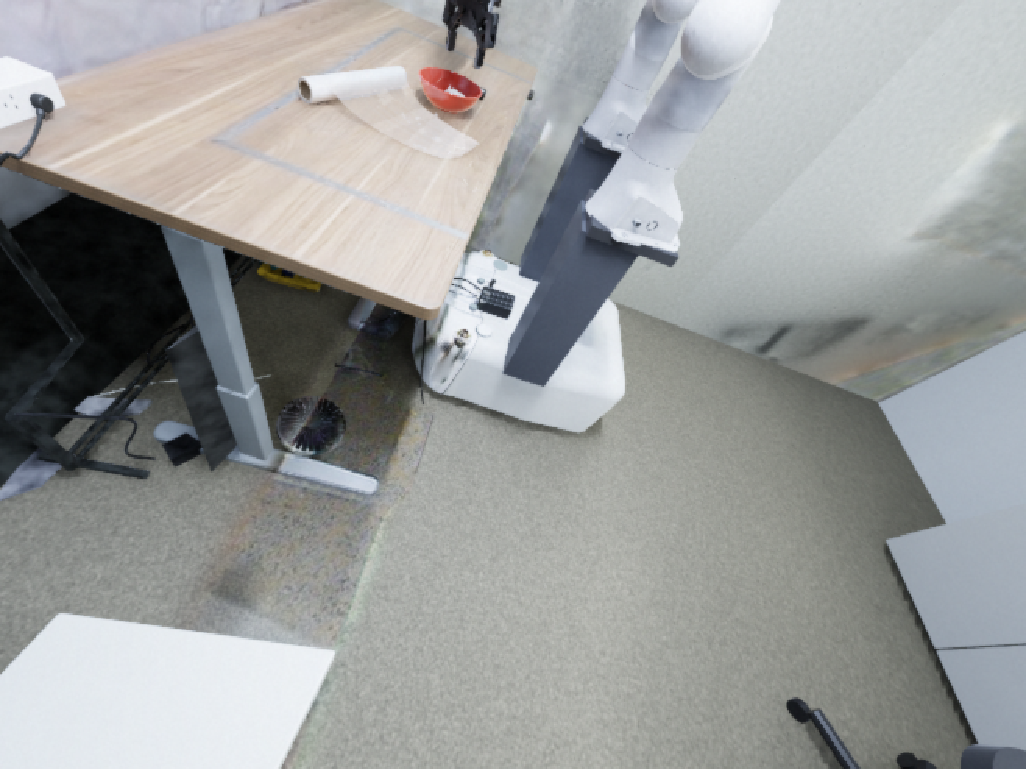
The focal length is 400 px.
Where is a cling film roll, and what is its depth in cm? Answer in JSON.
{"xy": [320, 92], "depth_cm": 84.4}
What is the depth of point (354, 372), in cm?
151.6
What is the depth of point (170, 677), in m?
0.75
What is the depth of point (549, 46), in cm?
148.5
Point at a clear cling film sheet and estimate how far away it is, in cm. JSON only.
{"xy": [381, 102], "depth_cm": 92.4}
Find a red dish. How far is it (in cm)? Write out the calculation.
Position in the image: (434, 89)
Edges: (419, 76), (475, 104)
Apparent span = √((475 - 419)² + (104 - 76)²) = 63 px
Real span ≈ 14.7 cm
Depth = focal length × real span / apparent span = 400 × 14.7 / 63 = 93.3 cm
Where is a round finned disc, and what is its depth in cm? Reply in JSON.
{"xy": [318, 418], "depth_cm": 129.4}
